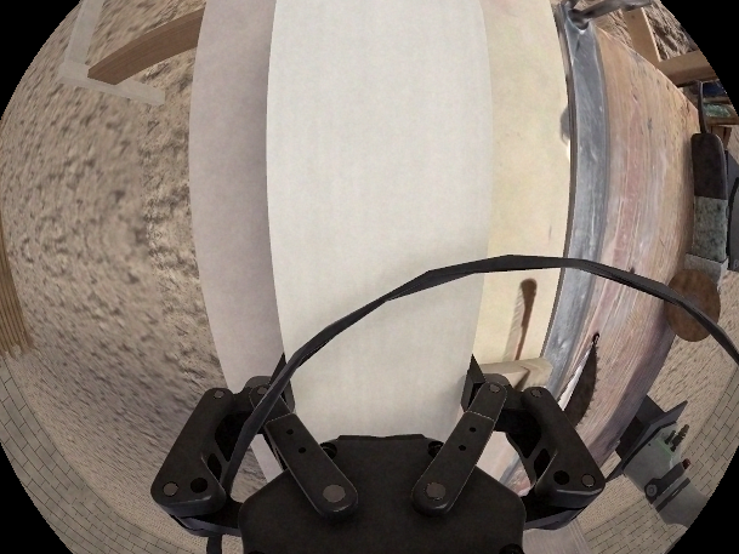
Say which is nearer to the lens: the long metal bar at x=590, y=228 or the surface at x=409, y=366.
It's the surface at x=409, y=366.
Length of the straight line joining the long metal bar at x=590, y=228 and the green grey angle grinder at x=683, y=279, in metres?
Just about 0.211 m.
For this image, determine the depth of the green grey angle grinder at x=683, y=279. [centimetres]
19.4 cm or so.
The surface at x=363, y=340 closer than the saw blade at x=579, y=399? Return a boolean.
True
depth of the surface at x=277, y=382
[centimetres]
It's about 7.8 cm away.
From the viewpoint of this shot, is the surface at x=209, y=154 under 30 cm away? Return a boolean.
True
